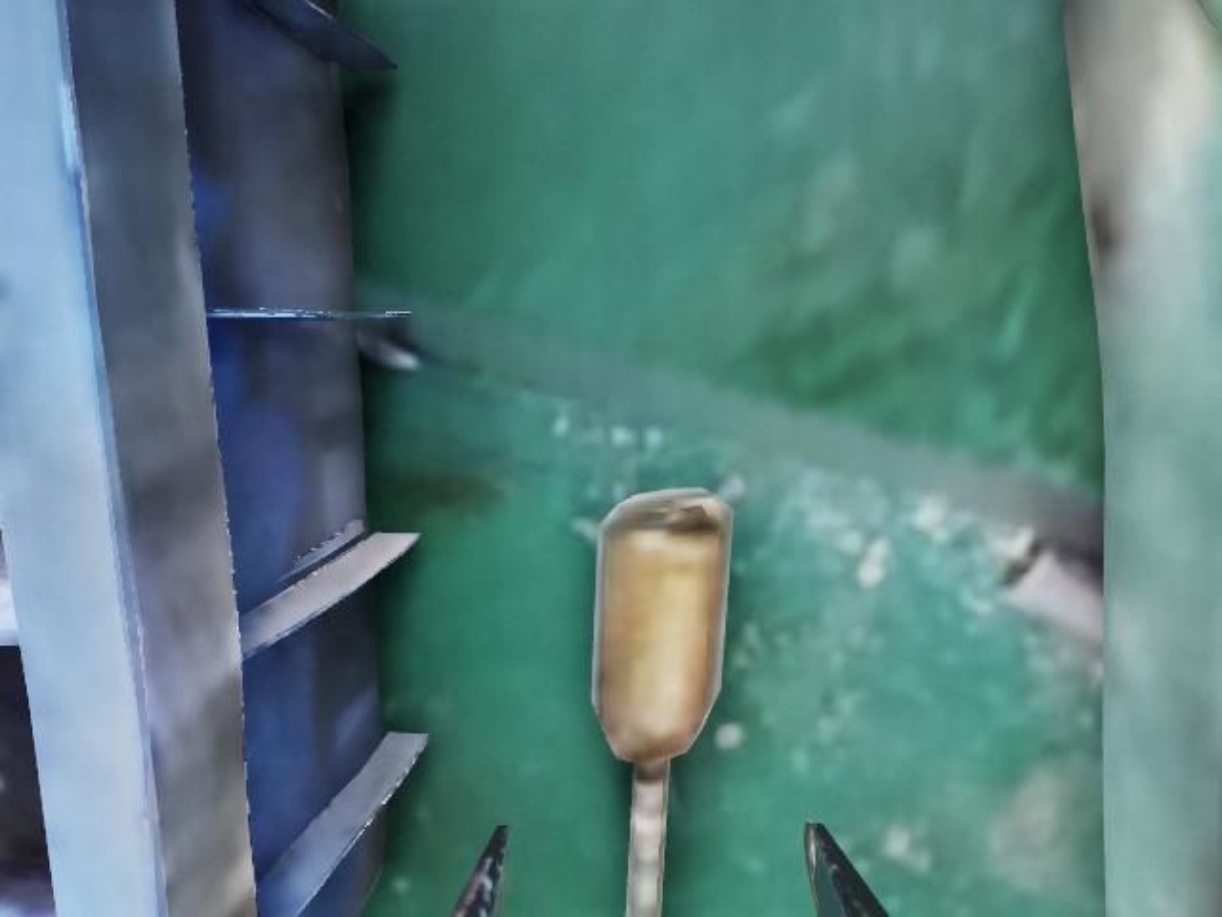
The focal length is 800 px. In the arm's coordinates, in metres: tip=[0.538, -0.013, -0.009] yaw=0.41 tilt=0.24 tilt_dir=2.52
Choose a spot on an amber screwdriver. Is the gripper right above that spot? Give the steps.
Amber screwdriver: pixel (653, 560)
Spot straight below the gripper: (672, 705)
Error right in the picture ≈ -0.004 m
Error up in the picture ≈ 0.032 m
Picture right, in the arm's axes = (cos(yaw), sin(yaw)) = (cos(0.41), sin(0.41)) = (0.917, 0.399)
Picture up, in the arm's axes = (-sin(yaw), cos(yaw)) = (-0.399, 0.917)
Move = error right × picture right + error up × picture up = -0.004 × (0.917, 0.399) + 0.032 × (-0.399, 0.917) = (-0.016, 0.028) m
Target = tip + move = (0.538, -0.013) + (-0.016, 0.028) = (0.522, 0.015) m
Length of the move = √((-0.016)² + 0.028²) = 0.032 m
Lined up (within 0.02 m)? 0.032 ≥ 0.02, so no
